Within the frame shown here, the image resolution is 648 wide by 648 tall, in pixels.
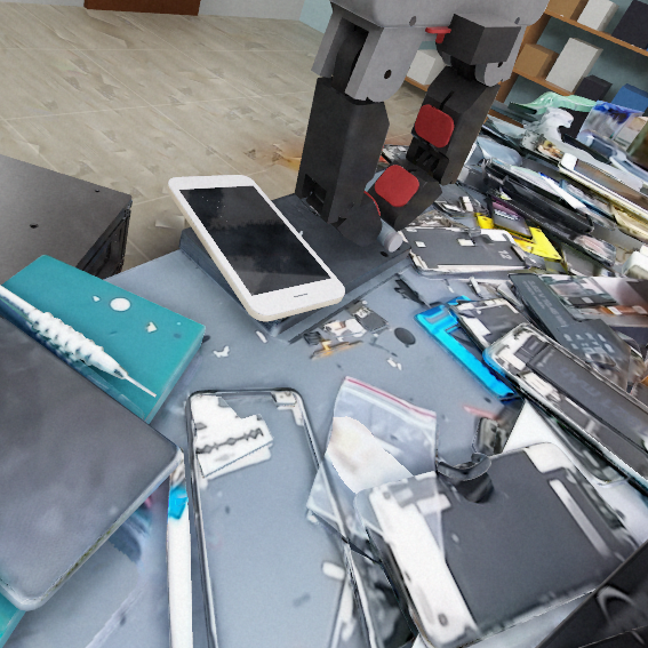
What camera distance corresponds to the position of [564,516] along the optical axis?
0.298 metres

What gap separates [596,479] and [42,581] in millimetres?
296

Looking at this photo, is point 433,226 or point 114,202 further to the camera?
point 114,202

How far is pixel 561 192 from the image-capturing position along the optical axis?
1.910 feet

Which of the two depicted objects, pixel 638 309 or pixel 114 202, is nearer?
pixel 638 309

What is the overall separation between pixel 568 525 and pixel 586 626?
2.25 inches

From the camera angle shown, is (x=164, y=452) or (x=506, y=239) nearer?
(x=164, y=452)

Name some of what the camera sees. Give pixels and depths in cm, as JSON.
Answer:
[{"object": "dark grey battery", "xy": [549, 303], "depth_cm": 45.1}, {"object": "open phone", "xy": [597, 399], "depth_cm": 37.1}]

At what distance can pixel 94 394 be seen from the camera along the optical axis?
0.237 m

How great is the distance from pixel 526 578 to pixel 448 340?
0.164 metres

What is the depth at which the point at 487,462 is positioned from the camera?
28.6 centimetres

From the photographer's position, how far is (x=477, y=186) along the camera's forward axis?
624 millimetres

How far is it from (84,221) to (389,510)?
757mm

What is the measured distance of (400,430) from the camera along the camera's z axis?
31.2 cm

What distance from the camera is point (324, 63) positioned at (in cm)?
27.0

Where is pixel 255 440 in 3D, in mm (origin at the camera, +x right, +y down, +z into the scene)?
(-36, 57, 279)

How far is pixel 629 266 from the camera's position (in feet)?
1.849

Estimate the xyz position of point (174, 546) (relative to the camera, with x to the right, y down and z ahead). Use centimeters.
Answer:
(-6.2, 8.9, 23.1)
